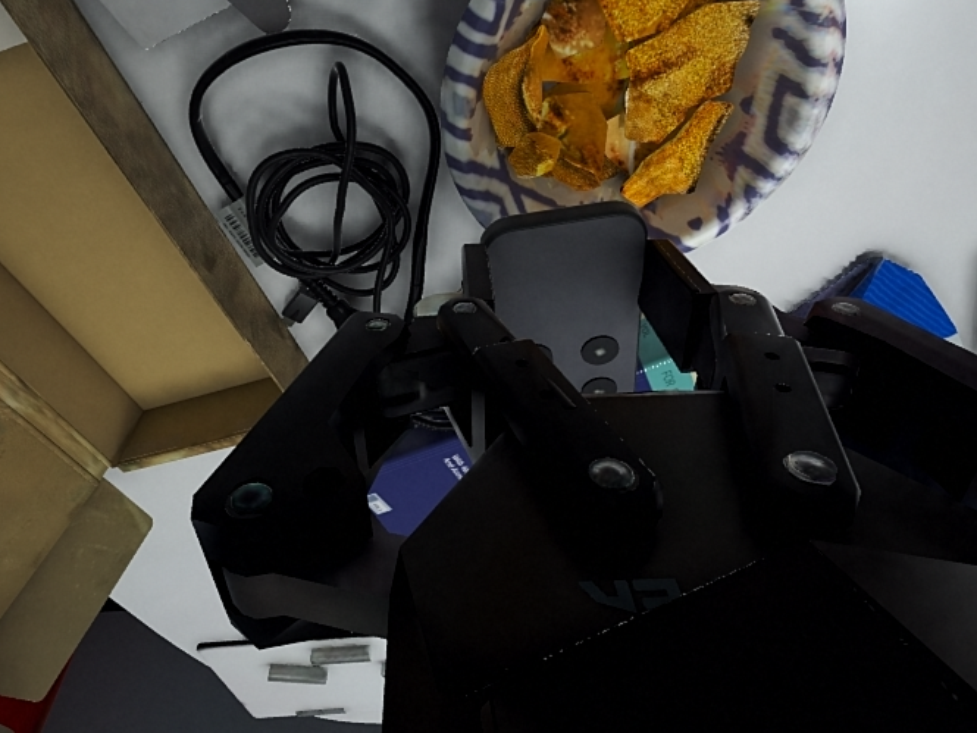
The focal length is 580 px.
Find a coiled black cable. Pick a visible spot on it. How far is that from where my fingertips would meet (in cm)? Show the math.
Where the fingertips would meet: at (561, 268), depth: about 17.1 cm
Coiled black cable: at (259, 212), depth: about 25.3 cm
Ahead = object depth - fingertip depth = 25.3 - 17.1 = 8.2 cm
Right of the fingertips: about -11.6 cm
Down from the fingertips: about -3.0 cm
Distance = sqrt(ahead^2 + right^2 + down^2) = sqrt(8.2^2 + (-11.6)^2 + (-3.0)^2) = 14.5 cm
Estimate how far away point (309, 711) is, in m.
0.693
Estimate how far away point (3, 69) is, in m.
0.241
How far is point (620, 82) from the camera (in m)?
0.244
